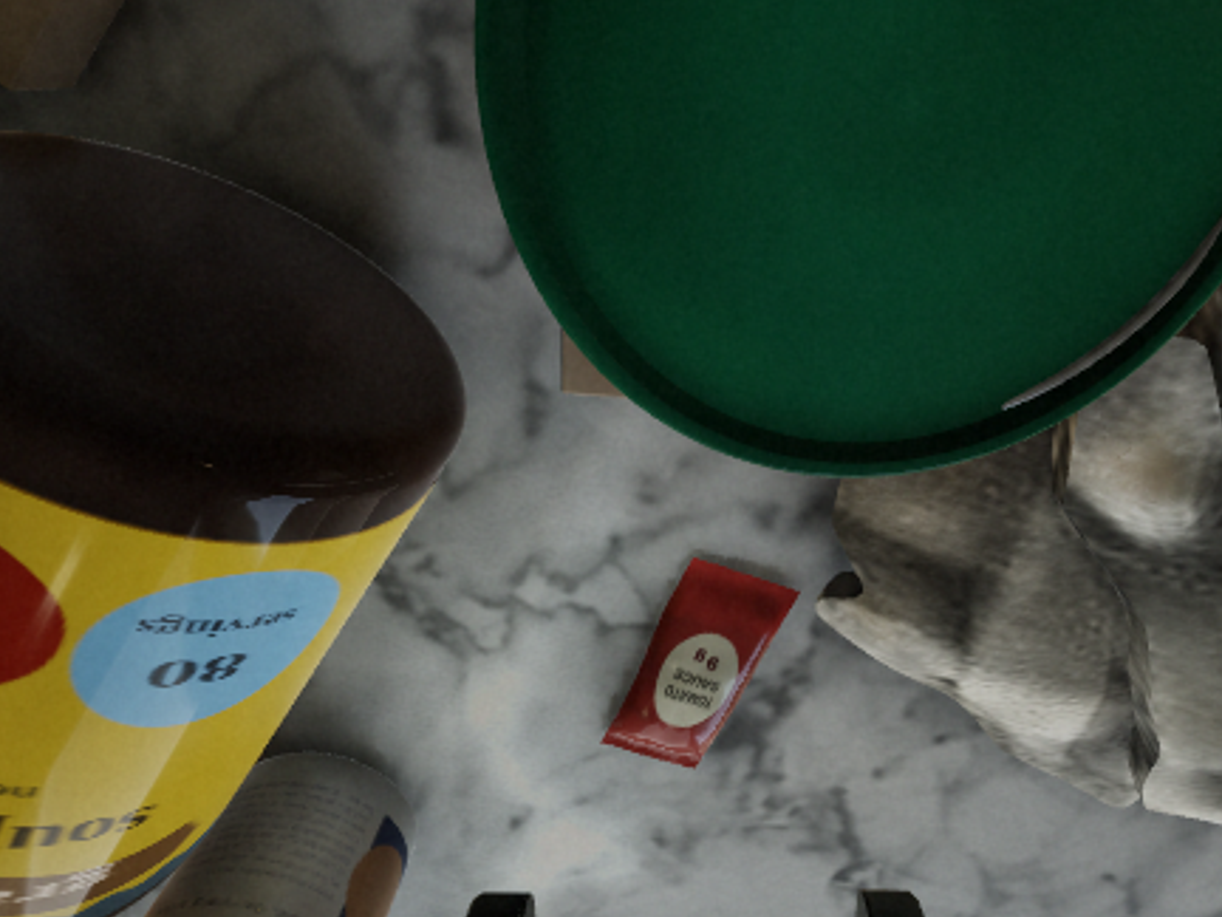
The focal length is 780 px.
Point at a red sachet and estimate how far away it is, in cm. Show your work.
Pixel: (728, 618)
Opposite edges: (651, 643), (743, 689)
Span in pixels = √((743 − 651)² + (689 − 643)²) = 103 px
Physical span ≈ 2.6 cm
Depth = focal length × physical span / span in pixels = 780 × 2.6 / 103 = 19.7 cm
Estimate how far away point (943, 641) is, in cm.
16.6
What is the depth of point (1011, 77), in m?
0.078
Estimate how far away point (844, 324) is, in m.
0.090
